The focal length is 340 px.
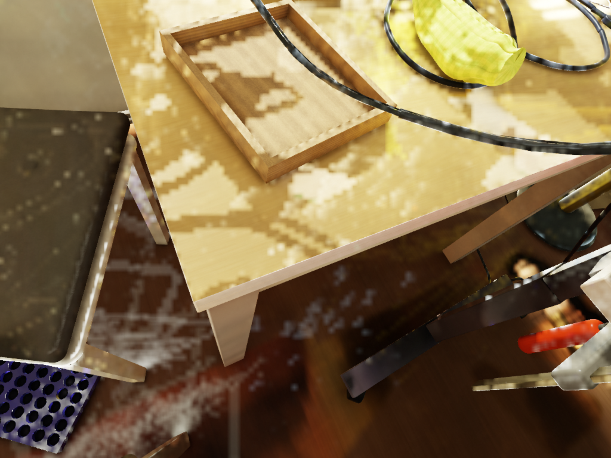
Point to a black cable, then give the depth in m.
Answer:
(595, 23), 0.588 m

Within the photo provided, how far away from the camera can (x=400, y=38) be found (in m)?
0.468

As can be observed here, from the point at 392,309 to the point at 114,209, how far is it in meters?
0.841

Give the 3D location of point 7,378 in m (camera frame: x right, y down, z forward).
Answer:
(-0.715, 0.359, 0.807)

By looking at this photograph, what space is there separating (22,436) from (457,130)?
106.4 cm

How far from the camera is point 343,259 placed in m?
1.127

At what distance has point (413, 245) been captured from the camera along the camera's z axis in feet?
3.948

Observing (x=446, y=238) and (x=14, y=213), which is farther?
(x=446, y=238)

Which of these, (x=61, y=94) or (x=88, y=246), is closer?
(x=88, y=246)

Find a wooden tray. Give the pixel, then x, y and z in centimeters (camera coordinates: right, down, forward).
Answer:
(210, 28), at (-10.5, -22.3, 37.5)

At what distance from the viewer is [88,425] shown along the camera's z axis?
80.4 centimetres

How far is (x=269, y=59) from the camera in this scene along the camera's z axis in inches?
15.22

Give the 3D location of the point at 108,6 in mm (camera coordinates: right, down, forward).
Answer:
(-227, -257, 388)

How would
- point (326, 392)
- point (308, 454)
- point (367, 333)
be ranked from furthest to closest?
point (367, 333) → point (326, 392) → point (308, 454)

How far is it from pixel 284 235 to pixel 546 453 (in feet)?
3.840

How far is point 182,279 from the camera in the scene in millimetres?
998

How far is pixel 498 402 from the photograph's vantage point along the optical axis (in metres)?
1.009

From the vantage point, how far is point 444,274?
1.175 meters

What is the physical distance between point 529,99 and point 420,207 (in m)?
0.272
